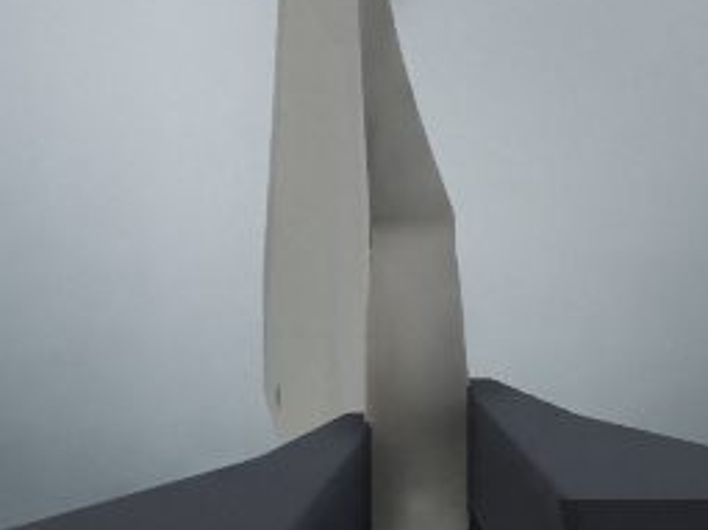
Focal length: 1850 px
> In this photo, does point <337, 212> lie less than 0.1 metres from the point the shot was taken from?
nope
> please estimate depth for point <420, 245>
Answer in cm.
15.7 centimetres
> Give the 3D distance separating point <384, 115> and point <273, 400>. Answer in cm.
21.1 centimetres
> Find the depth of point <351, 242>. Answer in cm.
26.0 centimetres
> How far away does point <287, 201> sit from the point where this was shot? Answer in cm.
34.7 centimetres
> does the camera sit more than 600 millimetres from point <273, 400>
nope
